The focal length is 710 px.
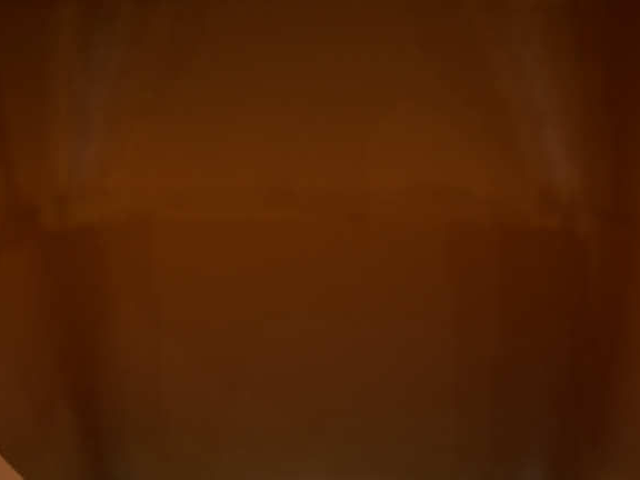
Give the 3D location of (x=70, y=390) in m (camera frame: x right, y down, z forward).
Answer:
(-0.029, 0.018, 0.084)

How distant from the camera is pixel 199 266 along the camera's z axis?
8.2 cm

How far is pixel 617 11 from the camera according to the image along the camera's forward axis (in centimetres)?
5.6

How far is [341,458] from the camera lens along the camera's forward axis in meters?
0.091

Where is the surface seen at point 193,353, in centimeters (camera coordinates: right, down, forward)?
(-1.5, 1.4, 8.7)

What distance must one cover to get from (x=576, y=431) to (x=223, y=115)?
0.053m

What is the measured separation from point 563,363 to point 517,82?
33 mm

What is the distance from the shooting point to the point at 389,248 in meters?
0.079

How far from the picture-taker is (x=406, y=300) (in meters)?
0.082

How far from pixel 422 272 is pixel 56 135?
4.2 cm

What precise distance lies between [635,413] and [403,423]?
0.029 metres

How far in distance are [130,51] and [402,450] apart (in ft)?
0.189

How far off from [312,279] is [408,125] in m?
0.021

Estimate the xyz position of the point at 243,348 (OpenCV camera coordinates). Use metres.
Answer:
(-0.009, 0.013, 0.086)

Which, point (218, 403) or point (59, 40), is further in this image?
point (218, 403)

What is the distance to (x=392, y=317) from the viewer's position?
0.271 ft

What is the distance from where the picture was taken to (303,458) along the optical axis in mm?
92

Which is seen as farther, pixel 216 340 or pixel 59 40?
pixel 216 340

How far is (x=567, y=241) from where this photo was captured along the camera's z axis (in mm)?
75

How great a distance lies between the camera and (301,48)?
68mm
